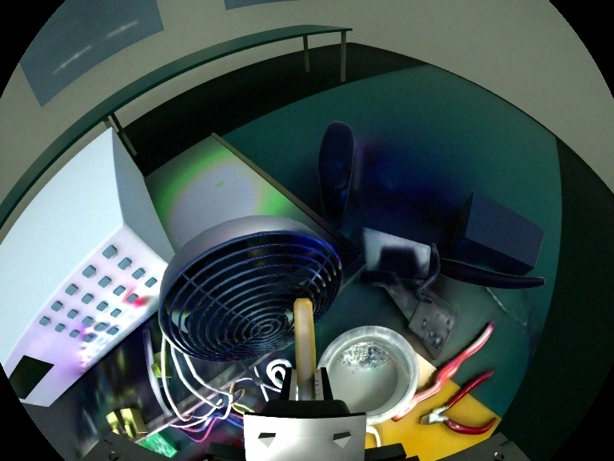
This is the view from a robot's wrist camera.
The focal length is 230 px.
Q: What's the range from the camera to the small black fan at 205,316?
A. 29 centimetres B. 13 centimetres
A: B.
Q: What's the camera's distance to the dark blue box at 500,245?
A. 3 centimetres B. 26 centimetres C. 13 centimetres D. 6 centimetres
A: B.
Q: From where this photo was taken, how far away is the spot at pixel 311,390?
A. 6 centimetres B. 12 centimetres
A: B.
